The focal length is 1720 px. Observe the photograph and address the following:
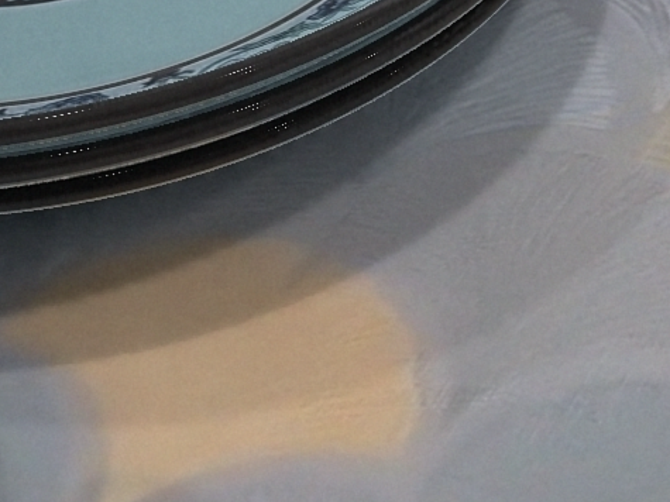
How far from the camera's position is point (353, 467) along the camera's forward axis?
0.709 feet

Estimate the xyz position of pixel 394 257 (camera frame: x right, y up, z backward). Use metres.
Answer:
(0.008, -0.001, -0.242)

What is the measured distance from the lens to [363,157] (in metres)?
0.26

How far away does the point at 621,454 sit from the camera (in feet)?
0.70

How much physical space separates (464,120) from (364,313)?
4.2 cm

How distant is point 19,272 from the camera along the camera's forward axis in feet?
0.81

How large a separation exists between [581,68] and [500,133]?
2.0 cm

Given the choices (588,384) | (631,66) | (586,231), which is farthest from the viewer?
(631,66)

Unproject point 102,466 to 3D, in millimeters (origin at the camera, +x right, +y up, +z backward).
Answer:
(-30, -28, -221)

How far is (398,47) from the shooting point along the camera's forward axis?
8.96 inches

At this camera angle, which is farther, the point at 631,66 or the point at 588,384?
the point at 631,66

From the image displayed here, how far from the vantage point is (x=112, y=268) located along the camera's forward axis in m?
0.25

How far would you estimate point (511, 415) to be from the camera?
0.720 ft

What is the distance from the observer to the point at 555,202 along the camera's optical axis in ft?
0.81

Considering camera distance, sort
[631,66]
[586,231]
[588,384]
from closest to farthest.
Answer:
[588,384]
[586,231]
[631,66]

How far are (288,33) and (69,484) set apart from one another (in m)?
0.07

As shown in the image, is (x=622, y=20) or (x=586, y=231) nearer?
(x=586, y=231)

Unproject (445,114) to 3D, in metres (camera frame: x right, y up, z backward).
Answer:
(0.017, 0.021, -0.263)

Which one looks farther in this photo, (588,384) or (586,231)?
(586,231)

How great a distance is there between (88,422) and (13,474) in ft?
0.04

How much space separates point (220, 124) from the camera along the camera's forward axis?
0.717 feet

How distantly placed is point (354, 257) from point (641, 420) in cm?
4.9
